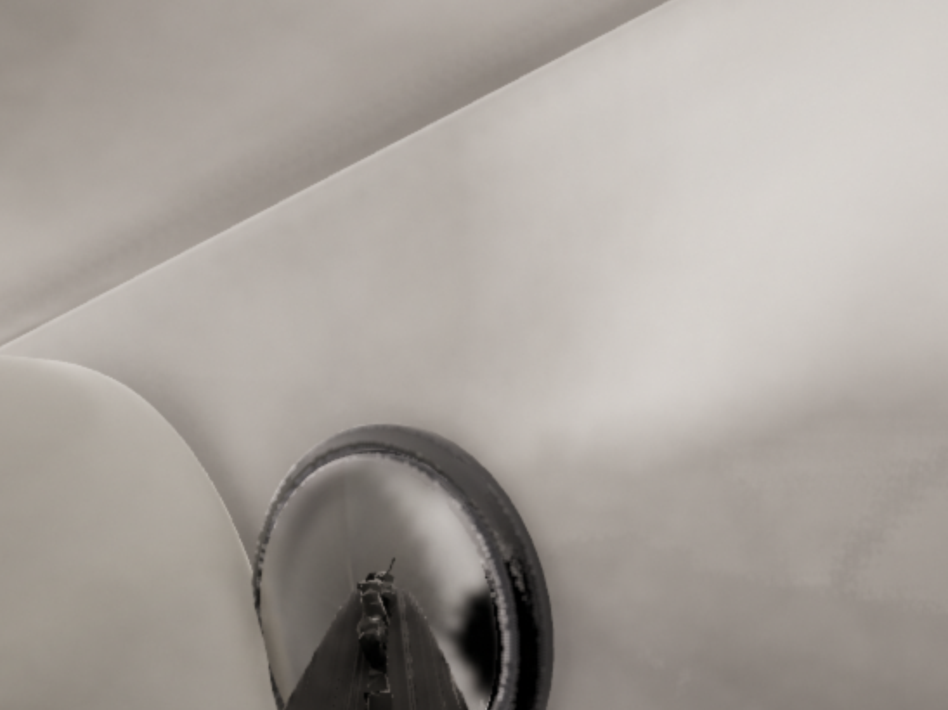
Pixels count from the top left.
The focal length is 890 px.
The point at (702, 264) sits 5.2 cm from the gripper's fingertips.
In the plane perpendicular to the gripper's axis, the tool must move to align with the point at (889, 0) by 4.8 cm right and 6.2 cm up.
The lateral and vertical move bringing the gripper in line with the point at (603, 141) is 2.5 cm right and 4.5 cm up.
